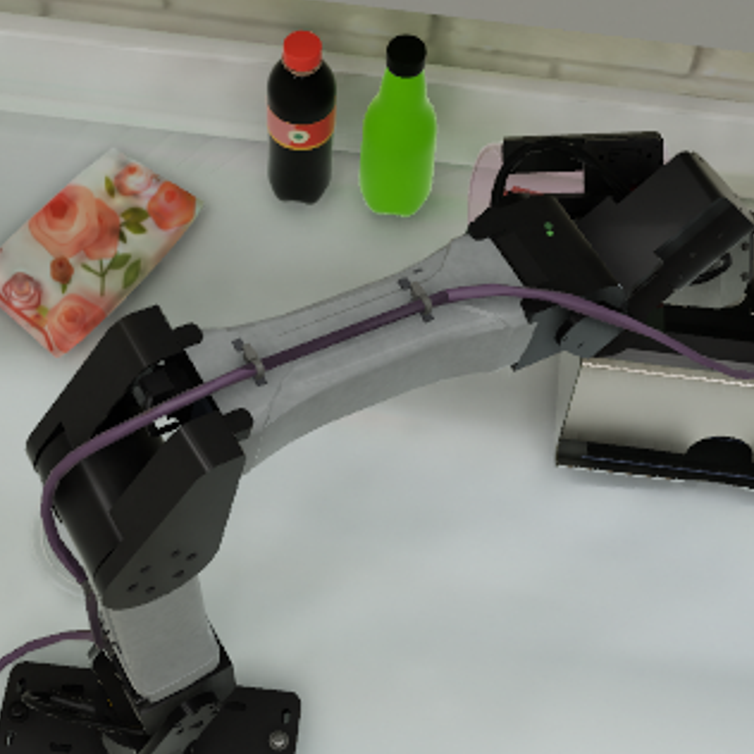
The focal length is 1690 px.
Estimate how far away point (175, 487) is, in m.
0.766
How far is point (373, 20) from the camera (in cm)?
134.7
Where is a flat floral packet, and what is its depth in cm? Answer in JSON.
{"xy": [58, 280], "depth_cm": 132.9}
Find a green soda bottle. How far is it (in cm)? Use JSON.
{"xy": [399, 130], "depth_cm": 131.1}
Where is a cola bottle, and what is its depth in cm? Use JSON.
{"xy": [297, 115], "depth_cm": 130.1}
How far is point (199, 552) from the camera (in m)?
0.825
